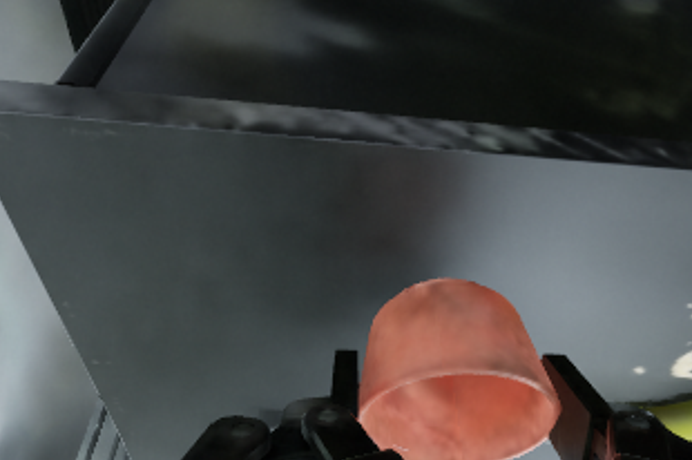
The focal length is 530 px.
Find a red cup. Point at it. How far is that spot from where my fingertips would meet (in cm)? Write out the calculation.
Where the fingertips would meet: at (445, 374), depth ≈ 17.1 cm
Red cup: at (429, 409), depth ≈ 18.5 cm
Ahead = object depth - fingertip depth = 18.5 - 17.1 = 1.4 cm
Right of the fingertips ≈ -0.3 cm
Down from the fingertips ≈ 1.4 cm
Total distance = √(ahead² + right² + down²) = √(1.4² + (-0.3)² + 1.4²) = 2.0 cm
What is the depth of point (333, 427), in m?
0.12
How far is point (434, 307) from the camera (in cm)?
15.1
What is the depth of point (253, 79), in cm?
19.1
